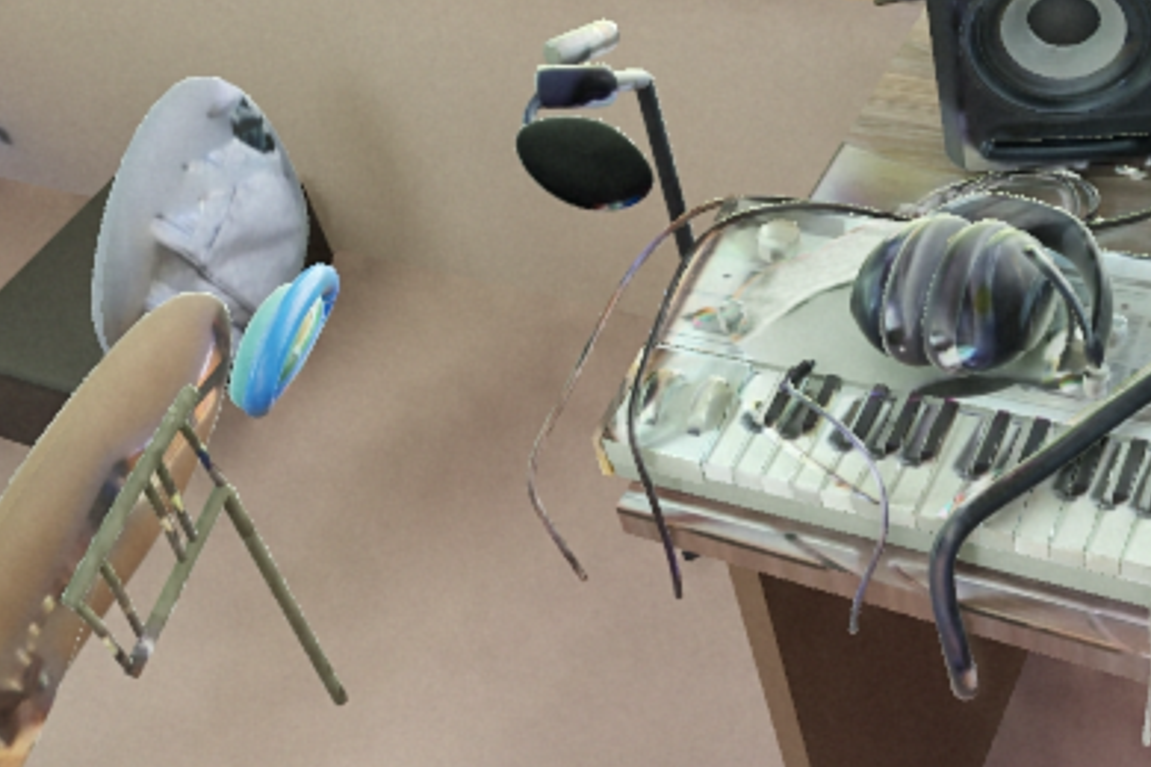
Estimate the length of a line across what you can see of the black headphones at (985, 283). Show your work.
Actual size ≈ 14.8 cm
Endpoints: (853, 283), (1112, 283)
Size in pixels = 1112 − 853 = 259 px
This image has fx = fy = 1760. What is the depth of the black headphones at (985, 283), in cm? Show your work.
Distance = focal length × actual size / size in pixels = 1760 × 14.8 / 259 = 100.6 cm
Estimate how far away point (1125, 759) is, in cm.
172.4
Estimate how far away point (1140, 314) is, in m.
1.05
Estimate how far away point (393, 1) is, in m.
2.20
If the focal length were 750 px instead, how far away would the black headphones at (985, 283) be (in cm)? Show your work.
Distance = focal length × actual size / size in pixels = 750 × 14.8 / 259 = 42.9 cm
